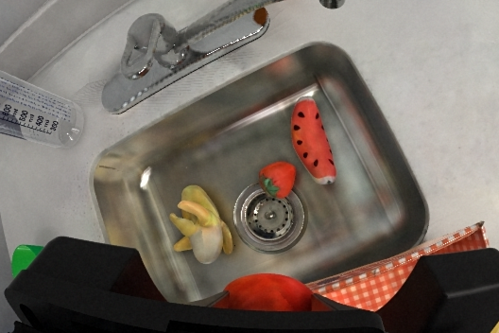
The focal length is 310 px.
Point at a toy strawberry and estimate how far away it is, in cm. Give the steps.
Location: (280, 181)
Opposite edges: (277, 161), (277, 197)
Size in the image = 197 - 161 = 36 px
Actual size ≈ 5.3 cm
Depth = focal length × actual size / size in the image = 310 × 5.3 / 36 = 45.6 cm
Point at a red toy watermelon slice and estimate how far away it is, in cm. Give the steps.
Location: (308, 148)
Opposite edges: (297, 100), (323, 184)
Size in the image = √((323 - 297)² + (184 - 100)²) = 88 px
Actual size ≈ 12.9 cm
Depth = focal length × actual size / size in the image = 310 × 12.9 / 88 = 45.4 cm
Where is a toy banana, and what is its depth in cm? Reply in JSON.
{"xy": [214, 236], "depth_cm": 43.0}
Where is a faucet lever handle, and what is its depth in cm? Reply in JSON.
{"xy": [146, 36], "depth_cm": 27.5}
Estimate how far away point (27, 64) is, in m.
0.413
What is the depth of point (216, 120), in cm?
48.0
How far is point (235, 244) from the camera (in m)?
0.474
